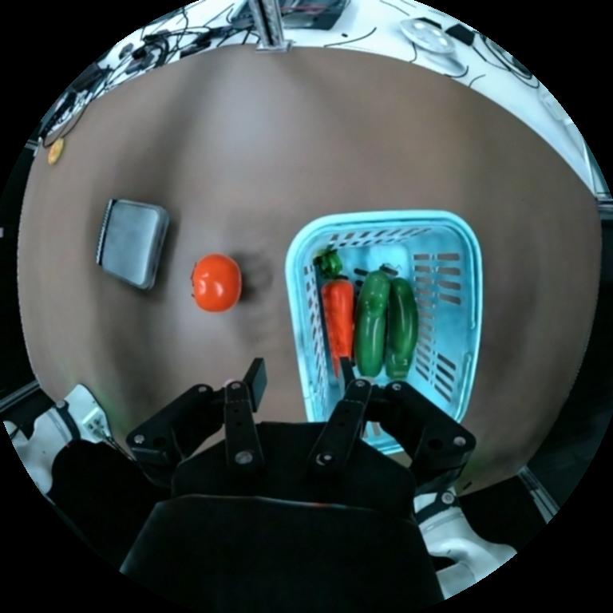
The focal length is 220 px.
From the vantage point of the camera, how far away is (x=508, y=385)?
0.367 meters

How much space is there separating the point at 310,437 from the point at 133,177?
20.96 inches

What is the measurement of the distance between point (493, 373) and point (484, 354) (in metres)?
0.073

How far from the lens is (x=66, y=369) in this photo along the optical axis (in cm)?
42.4

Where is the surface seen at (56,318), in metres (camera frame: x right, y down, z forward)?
(-0.800, 0.040, 0.388)

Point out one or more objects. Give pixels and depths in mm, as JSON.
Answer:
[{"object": "scale", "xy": [137, 252], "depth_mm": 301}, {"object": "blue shopping basket", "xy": [459, 239], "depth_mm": 185}, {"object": "green cucumber", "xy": [400, 308], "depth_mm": 301}, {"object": "carrot", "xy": [340, 340], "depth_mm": 317}, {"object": "tomato", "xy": [210, 277], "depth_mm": 255}]

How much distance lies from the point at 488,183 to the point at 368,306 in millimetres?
363

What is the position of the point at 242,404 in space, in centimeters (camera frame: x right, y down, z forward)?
(-2.8, 4.2, 8.8)

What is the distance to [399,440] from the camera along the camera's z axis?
91 mm

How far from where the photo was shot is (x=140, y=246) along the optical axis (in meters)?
0.299

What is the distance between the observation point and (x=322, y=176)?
30.7 centimetres

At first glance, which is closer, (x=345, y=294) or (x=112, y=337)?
(x=345, y=294)

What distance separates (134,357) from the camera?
386mm

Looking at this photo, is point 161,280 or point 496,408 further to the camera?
point 496,408

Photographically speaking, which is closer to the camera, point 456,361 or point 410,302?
point 456,361

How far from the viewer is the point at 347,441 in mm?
65

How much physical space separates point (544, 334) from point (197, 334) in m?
0.813

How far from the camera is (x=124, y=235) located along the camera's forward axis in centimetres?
29.6
